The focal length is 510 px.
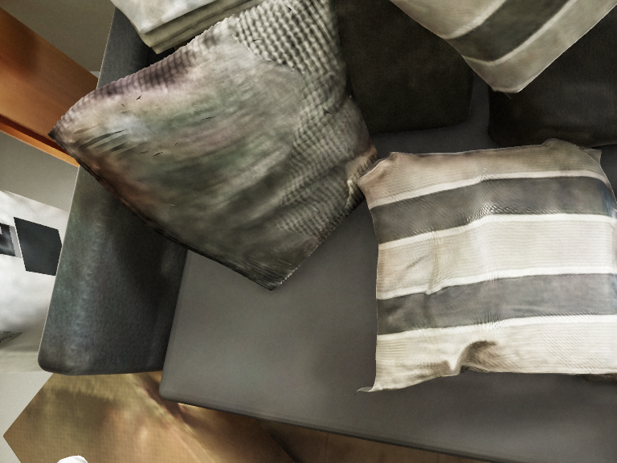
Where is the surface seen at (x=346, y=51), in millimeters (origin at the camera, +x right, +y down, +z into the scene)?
(66, -311, 882)

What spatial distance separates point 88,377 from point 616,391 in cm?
112.6

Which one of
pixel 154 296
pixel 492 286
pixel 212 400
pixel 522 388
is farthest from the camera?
pixel 154 296

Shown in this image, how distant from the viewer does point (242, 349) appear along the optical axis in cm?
110.5

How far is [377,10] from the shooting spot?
80.1 cm

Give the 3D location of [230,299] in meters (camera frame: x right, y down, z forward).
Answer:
(-0.175, 0.152, 1.144)

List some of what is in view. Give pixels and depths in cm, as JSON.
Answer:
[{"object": "grey knit pillow", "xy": [223, 142], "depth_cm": 82.6}, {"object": "striped pillow", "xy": [473, 248], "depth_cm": 83.8}]

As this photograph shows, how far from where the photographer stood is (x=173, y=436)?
1145mm

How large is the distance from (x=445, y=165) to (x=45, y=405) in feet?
3.612

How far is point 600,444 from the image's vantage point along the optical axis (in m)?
0.876

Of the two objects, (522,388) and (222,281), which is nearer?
(522,388)

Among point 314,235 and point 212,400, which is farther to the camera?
point 212,400

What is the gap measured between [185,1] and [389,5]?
0.332 metres

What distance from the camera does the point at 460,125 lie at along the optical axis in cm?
110.0

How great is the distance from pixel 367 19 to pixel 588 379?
70.2 centimetres

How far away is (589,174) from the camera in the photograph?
2.882ft

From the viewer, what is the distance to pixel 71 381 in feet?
4.102

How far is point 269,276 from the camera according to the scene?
1042 millimetres
